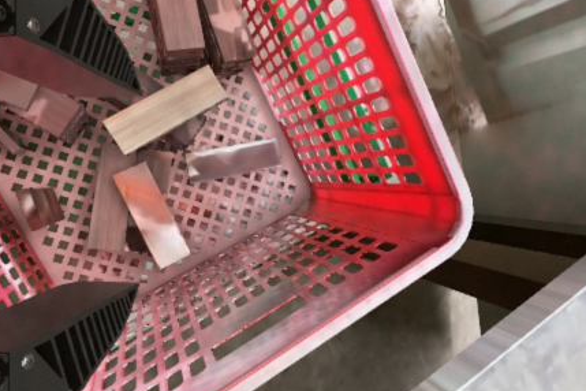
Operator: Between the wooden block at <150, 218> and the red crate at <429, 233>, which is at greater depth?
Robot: the wooden block
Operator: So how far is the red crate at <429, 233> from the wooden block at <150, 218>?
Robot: 39.5cm
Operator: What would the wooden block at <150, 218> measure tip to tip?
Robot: 14.6cm
